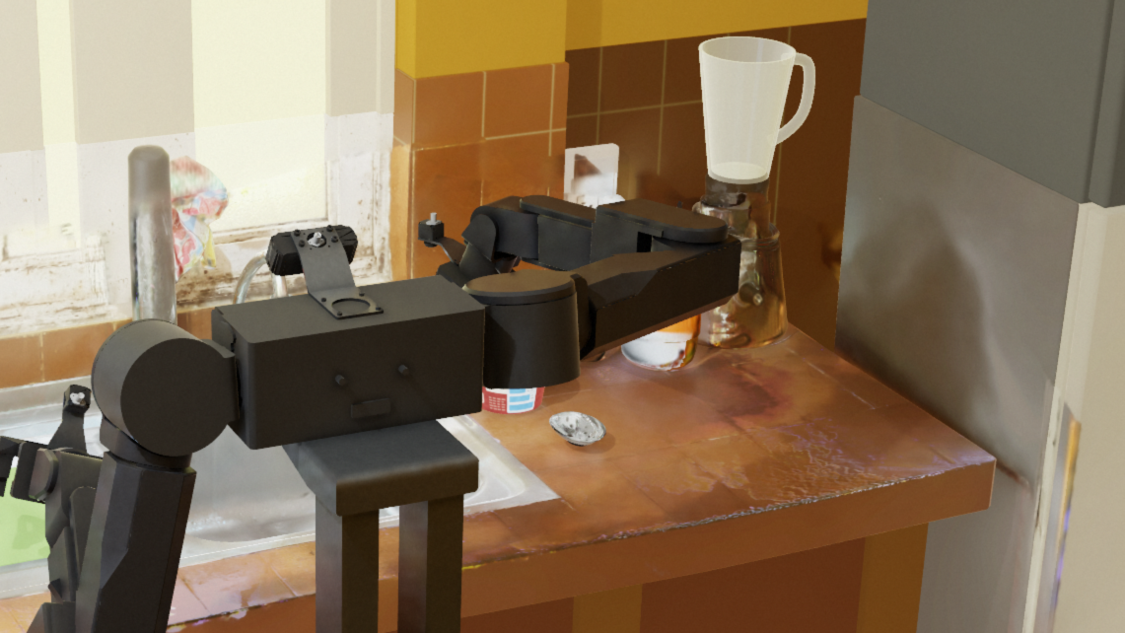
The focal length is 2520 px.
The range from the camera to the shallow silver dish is 10.6 ft.
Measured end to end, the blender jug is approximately 0.8 ft.
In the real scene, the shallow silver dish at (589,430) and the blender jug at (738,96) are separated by 1.7 ft, point to point.
